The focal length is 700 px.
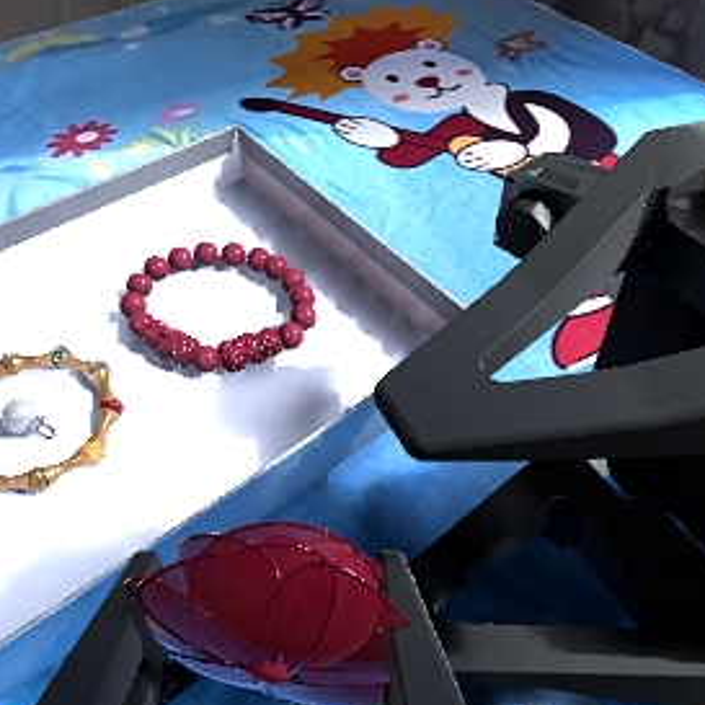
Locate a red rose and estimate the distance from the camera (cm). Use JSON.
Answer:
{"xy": [287, 608], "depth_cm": 9.4}

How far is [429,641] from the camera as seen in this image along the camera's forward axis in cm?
9.3

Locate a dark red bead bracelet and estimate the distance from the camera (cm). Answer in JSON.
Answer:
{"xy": [236, 347], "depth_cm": 28.7}

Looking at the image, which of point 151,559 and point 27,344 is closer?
point 151,559

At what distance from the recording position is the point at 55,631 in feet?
0.67

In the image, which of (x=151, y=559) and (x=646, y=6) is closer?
(x=151, y=559)

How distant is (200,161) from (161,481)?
0.17 meters

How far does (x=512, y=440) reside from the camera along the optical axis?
0.306ft

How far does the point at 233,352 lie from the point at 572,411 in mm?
209

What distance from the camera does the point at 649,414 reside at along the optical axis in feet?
0.30

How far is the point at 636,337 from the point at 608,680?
0.234 feet

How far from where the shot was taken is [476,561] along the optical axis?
0.15 m

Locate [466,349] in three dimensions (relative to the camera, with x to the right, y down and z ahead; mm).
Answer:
(17, 0, 105)

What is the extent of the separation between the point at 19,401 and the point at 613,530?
0.711ft

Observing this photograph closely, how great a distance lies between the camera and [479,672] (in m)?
0.13

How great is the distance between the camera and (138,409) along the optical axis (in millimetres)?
280

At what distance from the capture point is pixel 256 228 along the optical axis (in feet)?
1.16

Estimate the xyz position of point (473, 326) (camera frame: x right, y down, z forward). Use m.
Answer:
(0.019, -0.004, 0.108)
